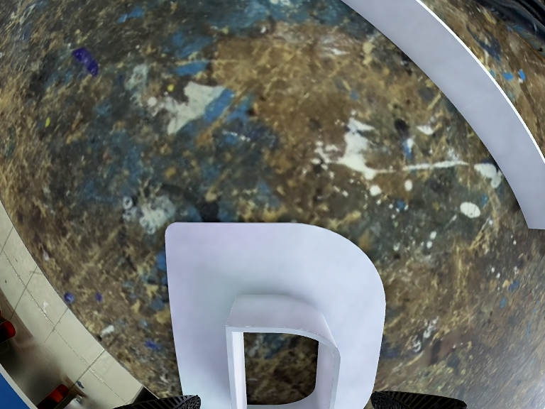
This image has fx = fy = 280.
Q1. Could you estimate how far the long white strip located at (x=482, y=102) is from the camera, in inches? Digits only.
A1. 5.5

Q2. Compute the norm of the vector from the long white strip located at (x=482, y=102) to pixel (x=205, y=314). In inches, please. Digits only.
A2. 8.9

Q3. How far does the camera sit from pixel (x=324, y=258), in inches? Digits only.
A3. 6.4

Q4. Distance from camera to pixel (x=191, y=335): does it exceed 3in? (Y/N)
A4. Y

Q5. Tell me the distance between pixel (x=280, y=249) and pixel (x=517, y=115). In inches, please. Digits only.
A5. 6.8

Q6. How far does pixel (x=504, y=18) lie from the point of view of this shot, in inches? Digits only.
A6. 6.0

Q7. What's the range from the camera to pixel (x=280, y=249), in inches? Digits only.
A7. 6.4

